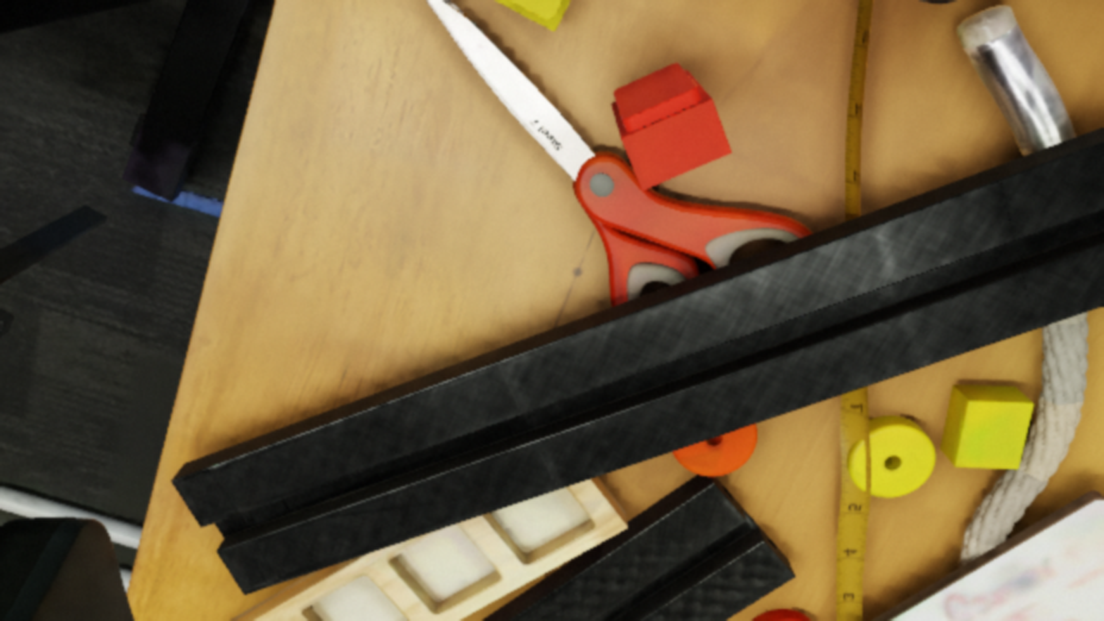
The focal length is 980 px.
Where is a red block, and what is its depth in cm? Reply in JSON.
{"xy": [683, 114], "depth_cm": 31.2}
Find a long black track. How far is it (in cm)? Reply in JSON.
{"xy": [620, 394], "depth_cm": 40.0}
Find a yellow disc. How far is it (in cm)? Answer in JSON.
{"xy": [894, 476], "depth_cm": 42.3}
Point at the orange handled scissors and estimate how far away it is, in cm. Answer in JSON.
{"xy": [671, 228], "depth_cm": 38.0}
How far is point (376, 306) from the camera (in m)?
0.41
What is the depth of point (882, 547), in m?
0.45
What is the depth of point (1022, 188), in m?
0.35
